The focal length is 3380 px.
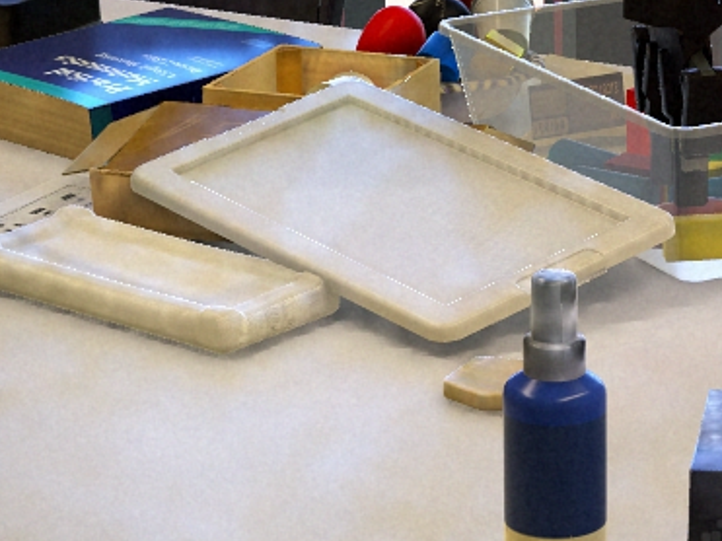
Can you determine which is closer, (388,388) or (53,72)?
(388,388)

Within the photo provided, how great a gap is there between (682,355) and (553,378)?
0.47m

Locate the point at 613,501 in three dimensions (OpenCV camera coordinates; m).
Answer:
(0.138, 0.126, 1.847)

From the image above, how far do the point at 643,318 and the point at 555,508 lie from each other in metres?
0.52

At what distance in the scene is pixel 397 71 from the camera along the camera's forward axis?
252.1 centimetres

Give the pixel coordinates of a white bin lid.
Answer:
[442,267]

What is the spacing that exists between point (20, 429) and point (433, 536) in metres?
0.29

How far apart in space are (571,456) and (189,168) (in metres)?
0.73

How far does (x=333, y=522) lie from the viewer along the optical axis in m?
1.83

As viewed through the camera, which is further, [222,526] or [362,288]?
[362,288]

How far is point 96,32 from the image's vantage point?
8.772 feet

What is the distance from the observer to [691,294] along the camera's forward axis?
7.135ft

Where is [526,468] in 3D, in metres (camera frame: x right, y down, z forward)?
(0.079, 0.095, 1.622)

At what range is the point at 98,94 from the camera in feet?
8.20

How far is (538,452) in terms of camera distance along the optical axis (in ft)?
5.30

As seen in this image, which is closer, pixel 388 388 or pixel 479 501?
pixel 479 501

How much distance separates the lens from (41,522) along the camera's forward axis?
183.6cm

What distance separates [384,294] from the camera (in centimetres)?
210.4
